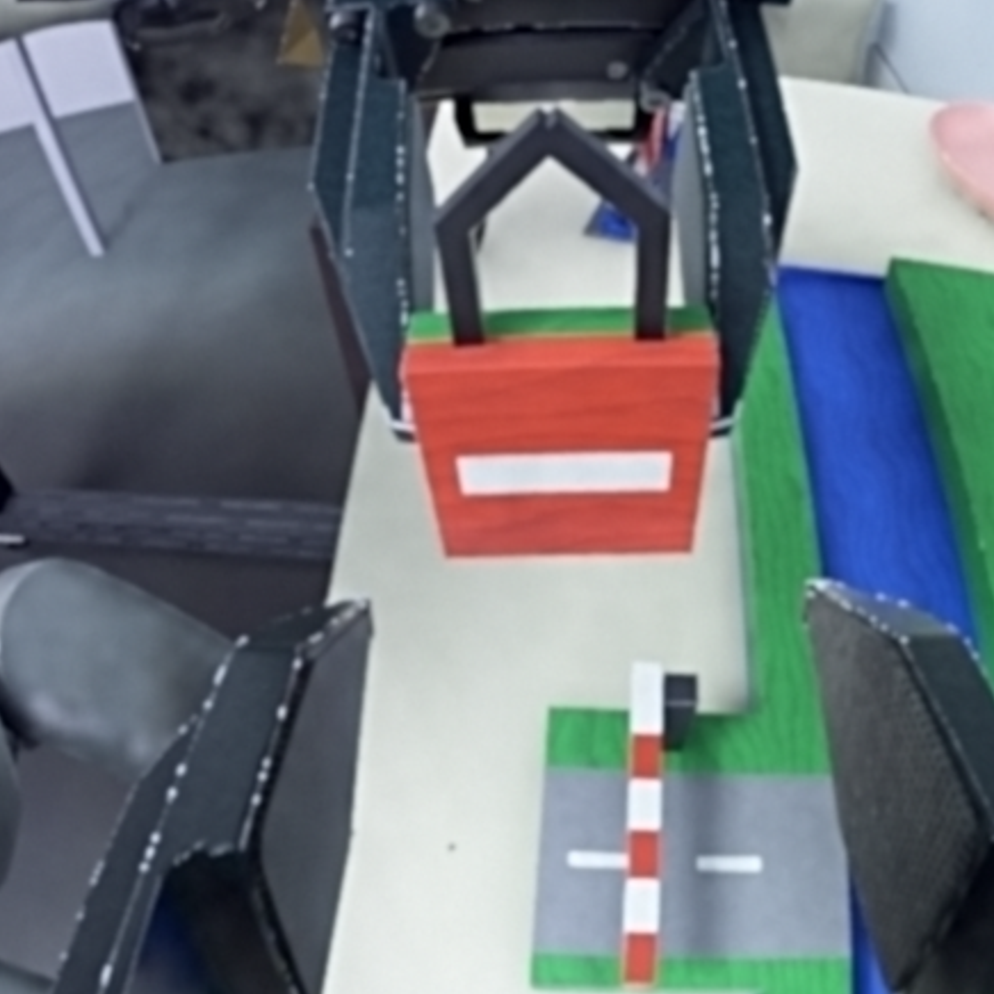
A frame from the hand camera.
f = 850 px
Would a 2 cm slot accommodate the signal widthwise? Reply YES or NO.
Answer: NO
